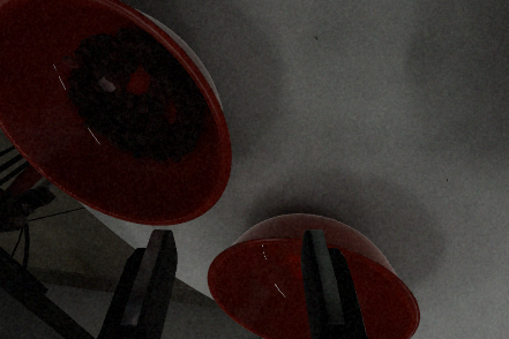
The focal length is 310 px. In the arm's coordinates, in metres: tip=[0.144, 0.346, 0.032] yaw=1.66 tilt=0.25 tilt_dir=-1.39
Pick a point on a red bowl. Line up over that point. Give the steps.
Red bowl: pixel (34, 106)
Where the gripper would land: (281, 110)
Gap right in the image ≈ -0.169 m
Gap up in the image ≈ -0.002 m
Image right, in the arm's axes = (cos(yaw), sin(yaw)) = (cos(1.66), sin(1.66)) = (-0.089, 0.996)
Image up, in the arm's axes = (-sin(yaw), cos(yaw)) = (-0.996, -0.089)
Move = gap right × image right + gap up × image up = -0.169 × (-0.089, 0.996) + (-0.002) × (-0.996, -0.089) = (0.017, -0.168) m
Goal = tip + move = (0.144, 0.346) + (0.017, -0.168) = (0.161, 0.178) m
Length of the move = √(0.017² + (-0.168)²) = 0.169 m
Lined up already (within 0.02 m)? 0.169 ≥ 0.02, so no
